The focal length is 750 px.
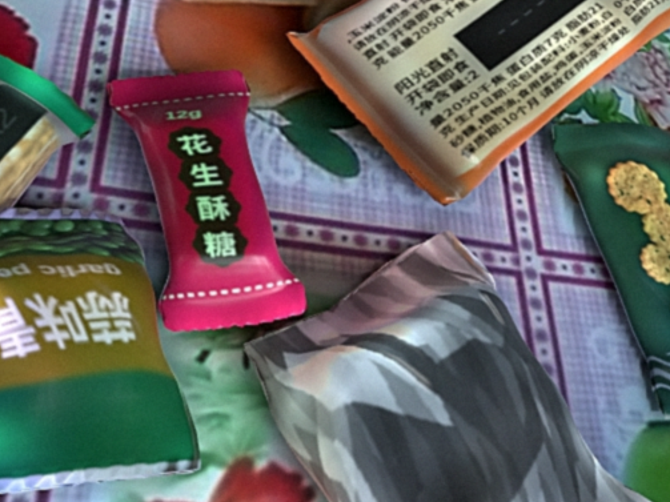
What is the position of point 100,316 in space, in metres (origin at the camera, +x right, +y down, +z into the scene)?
(-0.046, 0.013, 0.149)

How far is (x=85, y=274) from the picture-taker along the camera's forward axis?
152 mm

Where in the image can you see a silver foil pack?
[454, 461]

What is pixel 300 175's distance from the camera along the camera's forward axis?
205 mm

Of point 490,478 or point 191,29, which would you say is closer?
point 490,478

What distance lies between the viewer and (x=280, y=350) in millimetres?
170

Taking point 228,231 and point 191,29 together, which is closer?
point 228,231

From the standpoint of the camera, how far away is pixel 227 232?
16.8 centimetres

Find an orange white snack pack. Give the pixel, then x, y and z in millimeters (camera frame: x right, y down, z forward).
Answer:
[493, 16], at (45, -67, 212)

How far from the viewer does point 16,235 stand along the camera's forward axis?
0.16 meters

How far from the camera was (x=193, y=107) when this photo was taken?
0.19m

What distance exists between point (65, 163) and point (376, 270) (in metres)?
0.08

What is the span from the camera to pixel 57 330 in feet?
0.46

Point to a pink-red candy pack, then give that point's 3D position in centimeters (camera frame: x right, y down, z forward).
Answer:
(236, 245), at (-2.2, -0.1, 16.7)

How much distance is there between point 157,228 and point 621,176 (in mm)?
140

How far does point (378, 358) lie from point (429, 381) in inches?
0.47

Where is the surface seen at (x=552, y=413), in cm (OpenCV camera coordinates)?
(4.9, 3.6, 16.8)

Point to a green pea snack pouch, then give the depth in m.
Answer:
(60, 361), 0.140 m

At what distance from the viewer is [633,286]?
0.21 meters

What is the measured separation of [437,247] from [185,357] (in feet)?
0.24
